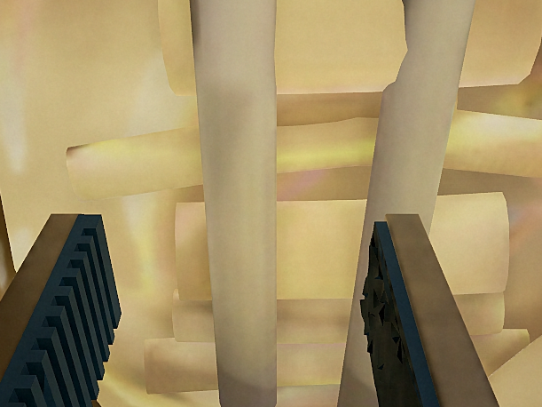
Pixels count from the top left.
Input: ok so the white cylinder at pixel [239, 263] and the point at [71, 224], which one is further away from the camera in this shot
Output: the white cylinder at pixel [239, 263]
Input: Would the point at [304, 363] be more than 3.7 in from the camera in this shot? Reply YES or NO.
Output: YES
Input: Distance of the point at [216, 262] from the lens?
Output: 14 cm
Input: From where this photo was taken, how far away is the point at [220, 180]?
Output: 13 cm
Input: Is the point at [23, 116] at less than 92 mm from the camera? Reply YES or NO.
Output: NO
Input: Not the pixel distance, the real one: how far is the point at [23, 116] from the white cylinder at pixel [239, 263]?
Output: 7 cm
